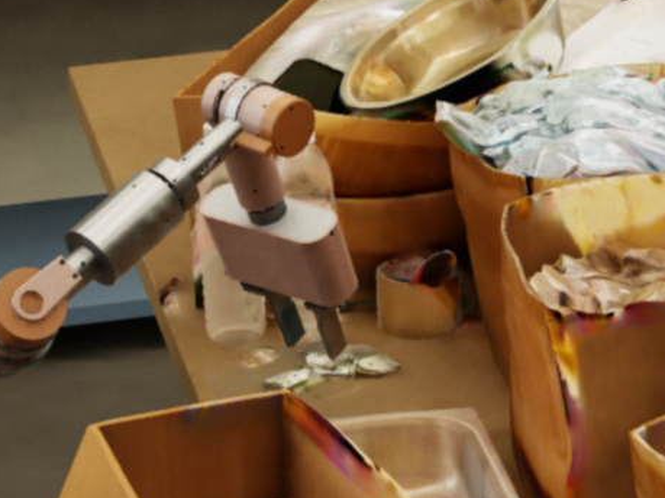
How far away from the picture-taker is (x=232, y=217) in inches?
134.16

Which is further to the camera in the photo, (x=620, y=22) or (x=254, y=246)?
(x=620, y=22)

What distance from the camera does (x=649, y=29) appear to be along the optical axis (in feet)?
12.647

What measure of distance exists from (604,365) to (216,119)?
443mm

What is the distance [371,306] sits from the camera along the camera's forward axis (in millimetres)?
3795

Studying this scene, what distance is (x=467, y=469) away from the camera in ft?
10.890

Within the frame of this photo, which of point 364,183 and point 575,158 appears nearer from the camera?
point 575,158

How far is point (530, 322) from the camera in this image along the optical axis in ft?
10.334

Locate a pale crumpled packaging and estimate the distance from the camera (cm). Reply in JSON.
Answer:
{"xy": [541, 90], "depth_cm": 353.2}

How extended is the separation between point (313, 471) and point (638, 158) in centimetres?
79.7

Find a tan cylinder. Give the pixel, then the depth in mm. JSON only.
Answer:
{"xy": [436, 316], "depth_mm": 3714}

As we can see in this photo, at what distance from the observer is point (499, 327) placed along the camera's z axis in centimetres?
354.9

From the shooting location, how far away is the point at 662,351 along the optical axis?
3.084 metres

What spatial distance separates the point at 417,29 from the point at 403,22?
0.67 inches

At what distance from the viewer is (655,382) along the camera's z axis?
309.3cm

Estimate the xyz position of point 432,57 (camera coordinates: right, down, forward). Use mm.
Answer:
(104, -200, 3869)

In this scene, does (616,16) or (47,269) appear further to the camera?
(616,16)

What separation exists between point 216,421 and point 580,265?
0.672 meters

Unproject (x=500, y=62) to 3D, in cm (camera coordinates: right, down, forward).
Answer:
(16.7, -18.5, 368.0)

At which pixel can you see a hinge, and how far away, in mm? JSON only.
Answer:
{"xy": [277, 384], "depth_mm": 3616}
